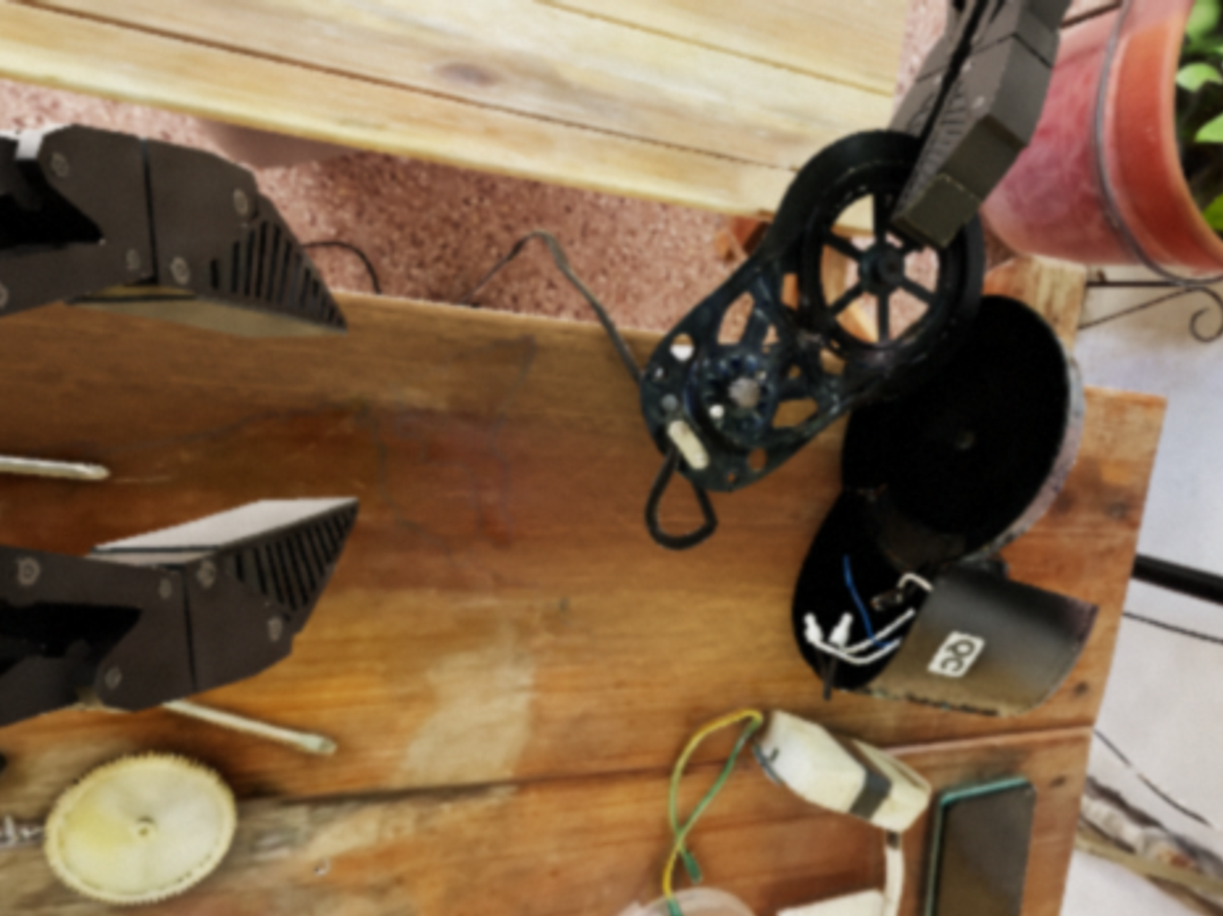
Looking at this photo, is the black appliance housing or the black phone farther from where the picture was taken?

black phone

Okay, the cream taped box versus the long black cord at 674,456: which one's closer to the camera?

long black cord

